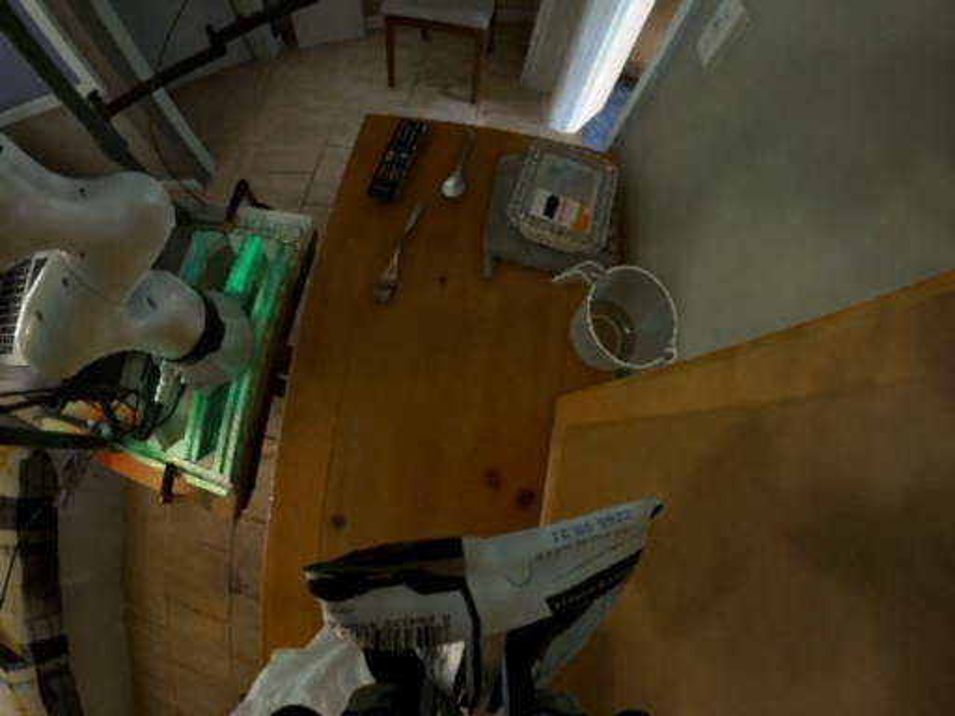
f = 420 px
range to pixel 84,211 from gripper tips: 0.448m
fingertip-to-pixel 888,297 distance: 0.240m
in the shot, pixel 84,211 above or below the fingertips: above
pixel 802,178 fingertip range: 0.423m
